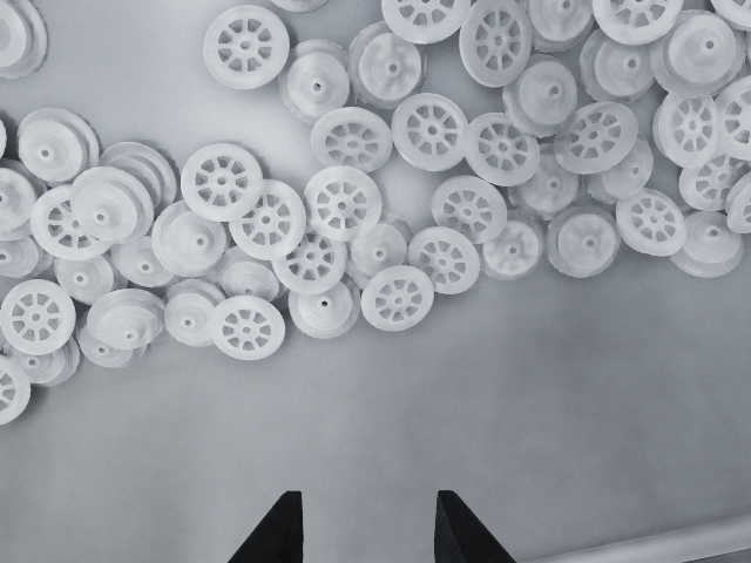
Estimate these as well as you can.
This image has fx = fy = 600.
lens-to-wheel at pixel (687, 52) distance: 190 mm.
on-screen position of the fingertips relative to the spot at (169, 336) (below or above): Below.
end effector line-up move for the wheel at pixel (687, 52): 102 mm to the right, 78 mm up.
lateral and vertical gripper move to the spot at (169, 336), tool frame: 80 mm to the left, 29 mm down.
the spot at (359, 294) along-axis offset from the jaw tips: 128 mm.
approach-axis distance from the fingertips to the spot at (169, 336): 131 mm.
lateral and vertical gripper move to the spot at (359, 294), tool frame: 3 mm to the left, 11 mm down.
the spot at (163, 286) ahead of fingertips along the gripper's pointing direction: 127 mm.
